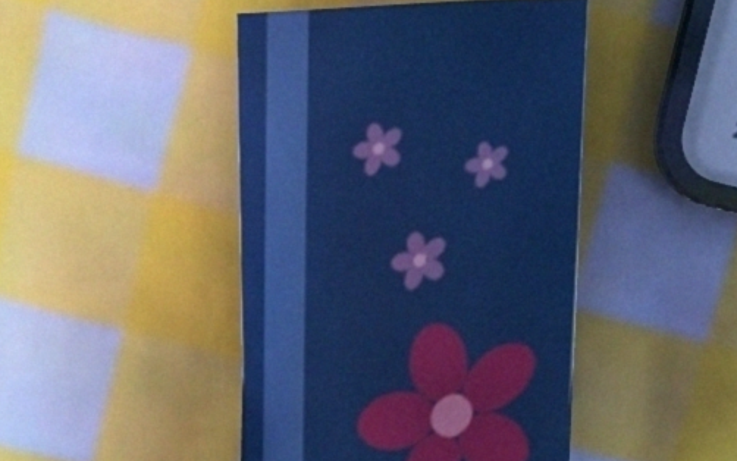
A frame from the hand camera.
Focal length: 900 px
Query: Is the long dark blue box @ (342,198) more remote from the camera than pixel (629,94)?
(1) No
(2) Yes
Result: 1
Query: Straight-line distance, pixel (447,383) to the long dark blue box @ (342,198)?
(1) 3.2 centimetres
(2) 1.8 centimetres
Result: 1
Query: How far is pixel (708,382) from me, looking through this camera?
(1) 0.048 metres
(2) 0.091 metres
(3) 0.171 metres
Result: 3
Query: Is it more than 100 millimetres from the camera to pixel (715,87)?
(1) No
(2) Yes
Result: 2
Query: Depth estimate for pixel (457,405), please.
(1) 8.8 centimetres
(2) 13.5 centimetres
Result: 2
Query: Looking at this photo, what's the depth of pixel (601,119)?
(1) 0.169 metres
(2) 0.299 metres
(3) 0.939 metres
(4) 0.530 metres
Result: 1
